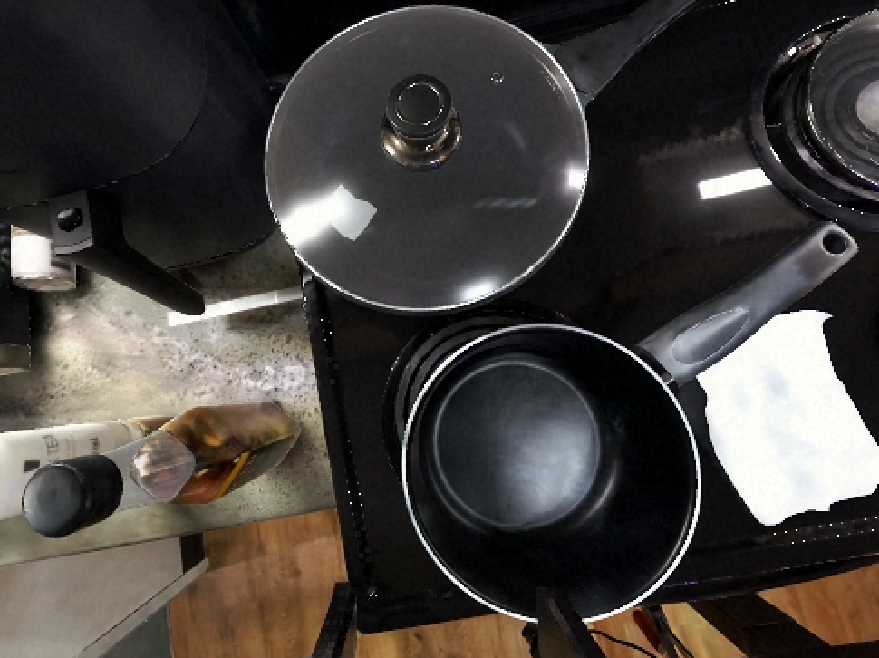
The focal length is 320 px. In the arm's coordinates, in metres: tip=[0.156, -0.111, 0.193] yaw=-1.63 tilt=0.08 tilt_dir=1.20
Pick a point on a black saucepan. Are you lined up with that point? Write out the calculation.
Black saucepan: at (586, 437)
Going straight down, the gripper lands at: (442, 464)
Offset right in the picture: about 0.130 m
Offset up in the picture: about 0.026 m
Picture right, in the arm's axes = (cos(yaw), sin(yaw)) = (cos(-1.63), sin(-1.63)) = (-0.059, -0.998)
Picture up, in the arm's axes = (-sin(yaw), cos(yaw)) = (0.998, -0.059)
Move = offset right * picture right + offset up * picture up = 0.130 * (-0.059, -0.998) + 0.026 * (0.998, -0.059) = (0.018, -0.131) m
Goal = tip + move = (0.156, -0.111) + (0.018, -0.131) = (0.174, -0.242) m
Distance to move = sqrt(0.018^2 + (-0.131)^2) = 0.132 m
Lined up (within 0.02 m)? 0.132 >= 0.02, so no
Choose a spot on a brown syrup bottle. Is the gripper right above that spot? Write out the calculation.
Brown syrup bottle: at (220, 454)
Going straight down, the gripper lands at: (442, 464)
Offset right in the picture: about -0.169 m
Offset up in the picture: about 0.022 m
Picture right, in the arm's axes = (cos(yaw), sin(yaw)) = (cos(-1.63), sin(-1.63)) = (-0.059, -0.998)
Picture up, in the arm's axes = (-sin(yaw), cos(yaw)) = (0.998, -0.059)
Move = offset right * picture right + offset up * picture up = -0.169 * (-0.059, -0.998) + 0.022 * (0.998, -0.059) = (0.032, 0.167) m
Goal = tip + move = (0.156, -0.111) + (0.032, 0.167) = (0.188, 0.056) m
Distance to move = sqrt(0.032^2 + 0.167^2) = 0.170 m
Lined up (within 0.02 m)? 0.170 >= 0.02, so no
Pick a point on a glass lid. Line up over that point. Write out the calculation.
Glass lid: at (435, 124)
Going straight down, the gripper lands at: (442, 464)
Offset right in the picture: about -0.003 m
Offset up in the picture: about 0.247 m
Picture right, in the arm's axes = (cos(yaw), sin(yaw)) = (cos(-1.63), sin(-1.63)) = (-0.059, -0.998)
Picture up, in the arm's axes = (-sin(yaw), cos(yaw)) = (0.998, -0.059)
Move = offset right * picture right + offset up * picture up = -0.003 * (-0.059, -0.998) + 0.247 * (0.998, -0.059) = (0.247, -0.012) m
Goal = tip + move = (0.156, -0.111) + (0.247, -0.012) = (0.403, -0.123) m
Distance to move = sqrt(0.247^2 + (-0.012)^2) = 0.247 m
Already lined up (within 0.02 m)? 0.247 >= 0.02, so no
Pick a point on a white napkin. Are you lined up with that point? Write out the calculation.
White napkin: at (785, 421)
Going straight down, the gripper lands at: (442, 464)
Offset right in the picture: about 0.308 m
Offset up in the picture: about 0.039 m
Picture right, in the arm's axes = (cos(yaw), sin(yaw)) = (cos(-1.63), sin(-1.63)) = (-0.059, -0.998)
Picture up, in the arm's axes = (-sin(yaw), cos(yaw)) = (0.998, -0.059)
Move = offset right * picture right + offset up * picture up = 0.308 * (-0.059, -0.998) + 0.039 * (0.998, -0.059) = (0.021, -0.310) m
Goal = tip + move = (0.156, -0.111) + (0.021, -0.310) = (0.177, -0.421) m
Distance to move = sqrt(0.021^2 + (-0.310)^2) = 0.311 m
Lined up (within 0.02 m)? 0.311 >= 0.02, so no
